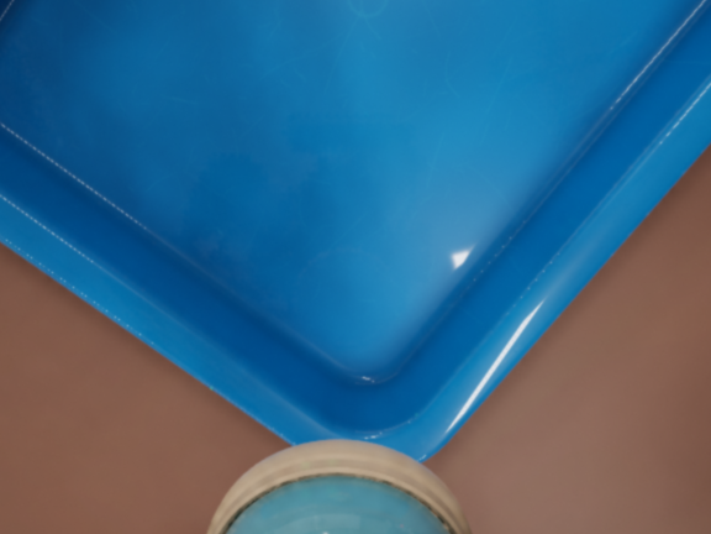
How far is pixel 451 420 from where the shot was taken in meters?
0.235

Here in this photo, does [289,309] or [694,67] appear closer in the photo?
[694,67]

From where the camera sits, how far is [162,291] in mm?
231

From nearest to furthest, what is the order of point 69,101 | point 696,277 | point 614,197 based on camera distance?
point 614,197 → point 69,101 → point 696,277

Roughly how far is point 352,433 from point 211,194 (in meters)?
0.113

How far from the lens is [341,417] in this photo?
24.3 centimetres

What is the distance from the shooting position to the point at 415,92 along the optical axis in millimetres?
241

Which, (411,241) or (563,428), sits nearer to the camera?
(411,241)

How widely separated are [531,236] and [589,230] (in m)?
0.027

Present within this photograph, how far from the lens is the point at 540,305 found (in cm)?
22.5

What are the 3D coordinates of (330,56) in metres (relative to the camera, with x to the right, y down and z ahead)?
(-0.010, -0.084, 0.237)

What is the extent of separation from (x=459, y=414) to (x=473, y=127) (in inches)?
4.54

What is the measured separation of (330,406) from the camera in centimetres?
24.5

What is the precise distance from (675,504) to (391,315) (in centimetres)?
16.8

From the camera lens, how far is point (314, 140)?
24.4 cm

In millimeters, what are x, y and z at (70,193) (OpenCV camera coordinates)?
(-114, -30, 241)

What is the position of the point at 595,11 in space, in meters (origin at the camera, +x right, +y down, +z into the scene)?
(0.095, -0.101, 0.235)

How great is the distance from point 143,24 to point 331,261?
0.120 m

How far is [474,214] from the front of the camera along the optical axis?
9.91 inches

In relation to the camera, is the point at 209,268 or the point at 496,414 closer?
the point at 209,268

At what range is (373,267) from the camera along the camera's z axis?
0.256 meters

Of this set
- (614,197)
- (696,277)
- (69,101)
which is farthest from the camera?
(696,277)

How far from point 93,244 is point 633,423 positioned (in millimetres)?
247
